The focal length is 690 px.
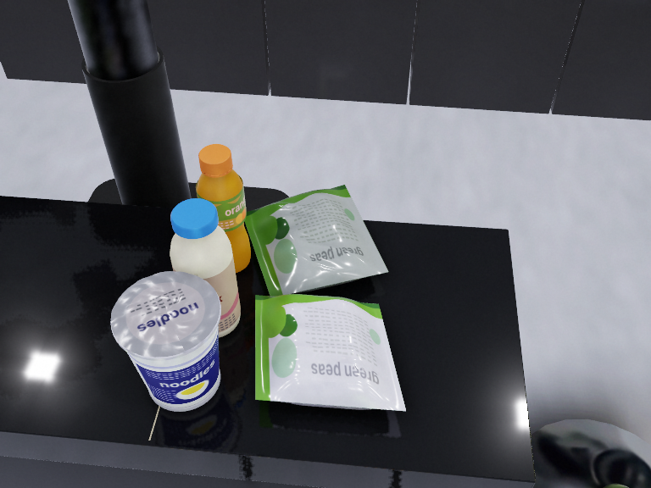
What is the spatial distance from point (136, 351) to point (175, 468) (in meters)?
0.156

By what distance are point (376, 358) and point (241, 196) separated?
0.213 metres

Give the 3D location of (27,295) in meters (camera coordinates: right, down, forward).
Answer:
(-0.327, 0.056, 0.752)

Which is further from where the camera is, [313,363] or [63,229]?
[63,229]

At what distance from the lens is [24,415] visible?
2.136 feet

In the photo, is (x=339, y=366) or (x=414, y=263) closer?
(x=339, y=366)

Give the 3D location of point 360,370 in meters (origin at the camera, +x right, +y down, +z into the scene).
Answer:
(0.032, 0.116, 0.629)

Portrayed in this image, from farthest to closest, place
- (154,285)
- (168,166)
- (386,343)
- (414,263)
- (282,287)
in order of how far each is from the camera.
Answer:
(168,166)
(414,263)
(282,287)
(386,343)
(154,285)

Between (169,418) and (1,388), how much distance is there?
6.83 inches

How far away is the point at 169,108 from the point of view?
142.0cm

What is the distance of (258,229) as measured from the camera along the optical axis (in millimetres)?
790

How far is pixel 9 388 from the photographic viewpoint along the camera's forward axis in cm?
67.1

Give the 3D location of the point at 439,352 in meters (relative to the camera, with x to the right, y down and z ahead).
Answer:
(0.116, 0.110, 0.701)

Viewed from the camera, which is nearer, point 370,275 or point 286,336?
point 286,336

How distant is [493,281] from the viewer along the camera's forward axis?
30.13 inches

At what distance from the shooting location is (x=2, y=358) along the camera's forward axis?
2.281 ft

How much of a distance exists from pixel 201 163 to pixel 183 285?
125 millimetres

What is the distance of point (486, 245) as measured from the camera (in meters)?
0.804

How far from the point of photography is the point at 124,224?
82.7 cm

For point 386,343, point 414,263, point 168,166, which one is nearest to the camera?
point 386,343

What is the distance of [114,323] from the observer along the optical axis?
1.932ft

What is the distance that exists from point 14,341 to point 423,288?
0.436 meters

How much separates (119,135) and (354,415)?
3.117ft
